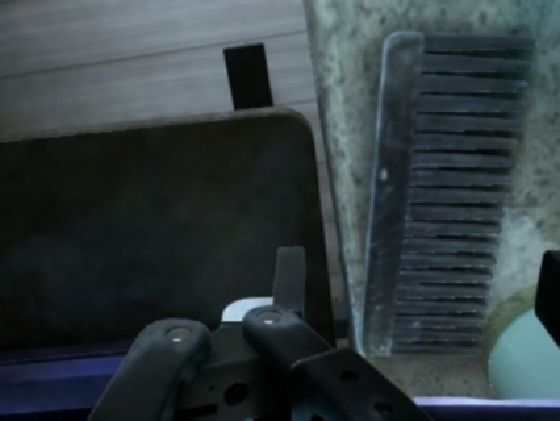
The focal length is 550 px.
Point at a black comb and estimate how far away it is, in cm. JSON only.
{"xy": [402, 80], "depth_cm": 22.2}
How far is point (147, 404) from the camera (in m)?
0.092
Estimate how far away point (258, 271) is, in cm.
38.2
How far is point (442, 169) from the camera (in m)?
0.242
